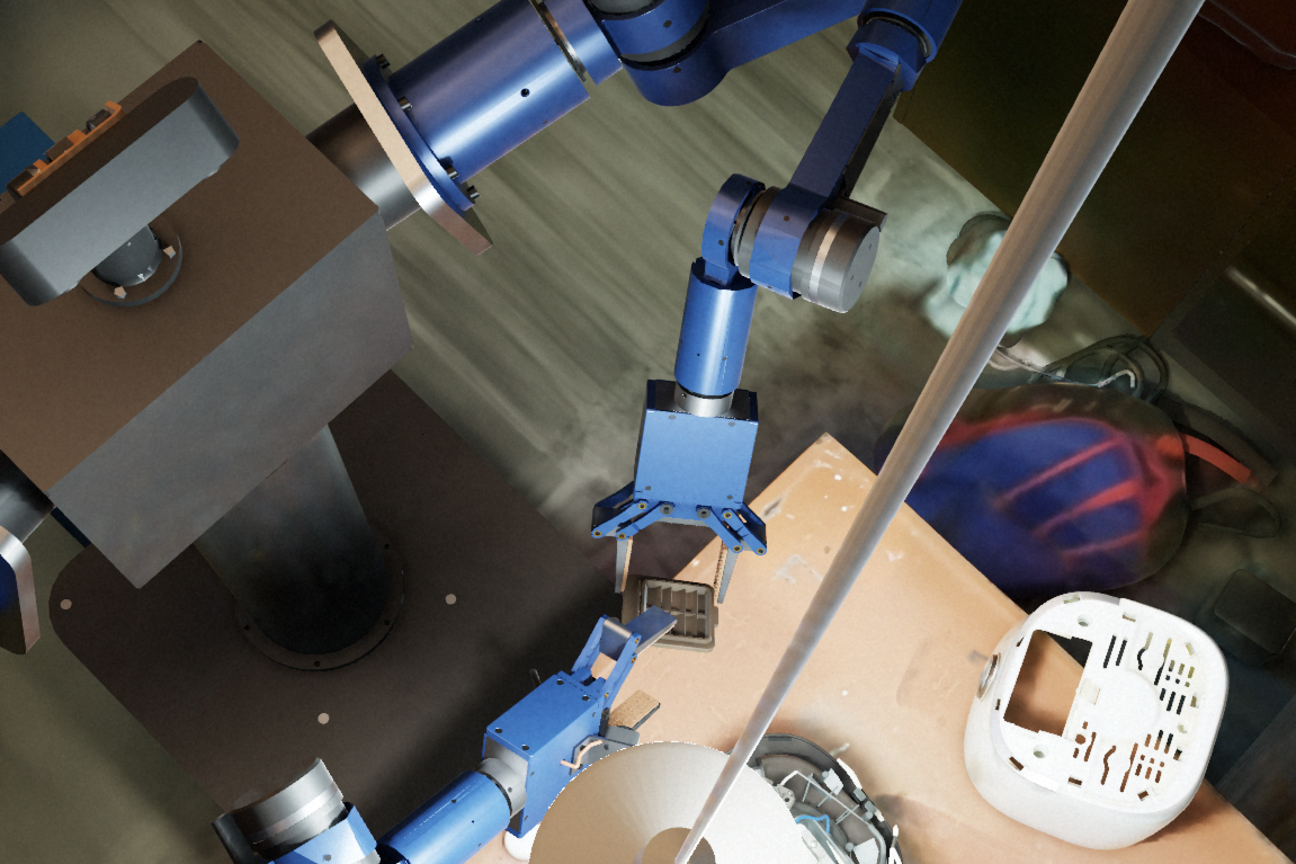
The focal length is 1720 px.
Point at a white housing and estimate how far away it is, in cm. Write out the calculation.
Position in the image: (1196, 659)
Endpoints: (1055, 836), (1133, 601)
Size in pixels = √((1133 − 1055)² + (836 − 601)²) = 248 px
Physical size ≈ 23.5 cm
Depth = focal length × physical size / size in pixels = 1720 × 23.5 / 248 = 163.0 cm
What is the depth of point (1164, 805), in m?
1.512
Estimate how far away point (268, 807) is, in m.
1.018
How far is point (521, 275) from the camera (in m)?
2.503
